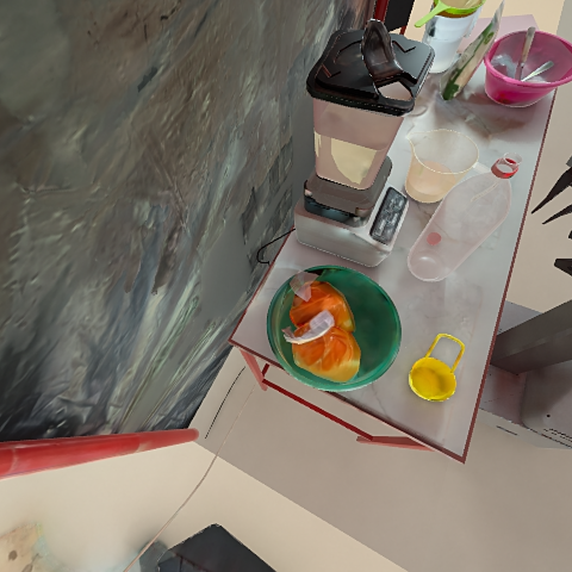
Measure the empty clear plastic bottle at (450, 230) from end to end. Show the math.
Actual size ~ 31.2 cm
Opposite edges: (411, 271), (522, 159)
Apparent size = sqrt((522 - 411)**2 + (271 - 159)**2) = 158 px
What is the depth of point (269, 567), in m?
1.299
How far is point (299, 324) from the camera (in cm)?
69.9
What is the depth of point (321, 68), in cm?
48.6
